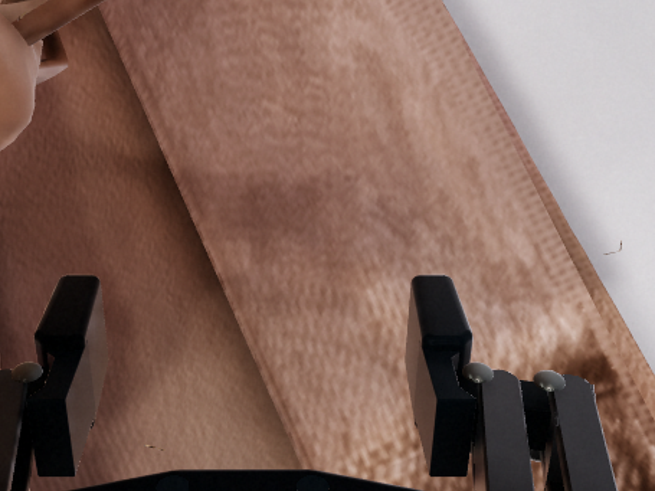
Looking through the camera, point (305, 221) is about 8.4 in away.
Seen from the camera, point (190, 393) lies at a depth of 8.6 in.
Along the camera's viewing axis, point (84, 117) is 9.1 in out.
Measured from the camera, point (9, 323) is 8.6 in away.
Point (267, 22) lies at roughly 8.5 in from the camera.
